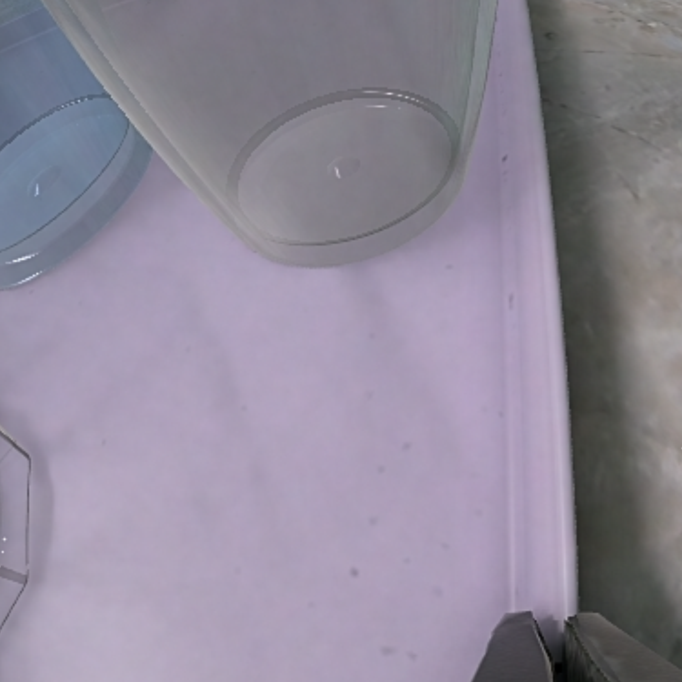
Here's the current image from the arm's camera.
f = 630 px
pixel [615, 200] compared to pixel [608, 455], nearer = pixel [608, 455]
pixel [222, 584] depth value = 94 mm
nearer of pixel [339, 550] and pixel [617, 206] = pixel [339, 550]
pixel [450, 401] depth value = 101 mm
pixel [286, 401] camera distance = 109 mm
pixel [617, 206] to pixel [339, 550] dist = 93 mm
